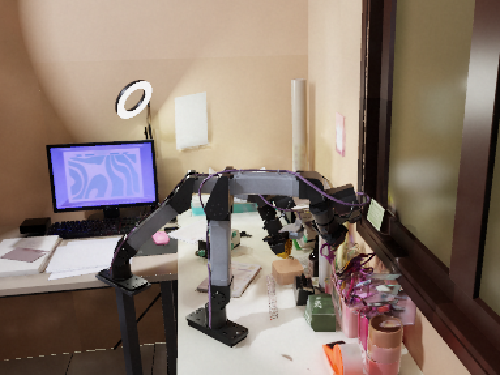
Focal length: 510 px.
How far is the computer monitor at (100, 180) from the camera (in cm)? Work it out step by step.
True span ≈ 45.1 cm
Opposite edges: (49, 183), (157, 178)
Span in pixels = √((157 − 49)² + (183 − 178)²) = 108 px
Depth = focal length × true span / span in pixels = 510 × 45.1 / 108 = 213.0 cm
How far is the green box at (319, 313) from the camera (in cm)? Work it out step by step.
True span ≈ 11.5 cm
Opposite edges: (319, 293), (319, 331)
Span in pixels = 331 − 293 = 38 px
Depth = focal length × true span / span in pixels = 510 × 11.5 / 38 = 154.3 cm
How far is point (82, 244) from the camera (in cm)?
205.8
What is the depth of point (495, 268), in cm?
103.3
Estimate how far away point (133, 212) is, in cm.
237.8
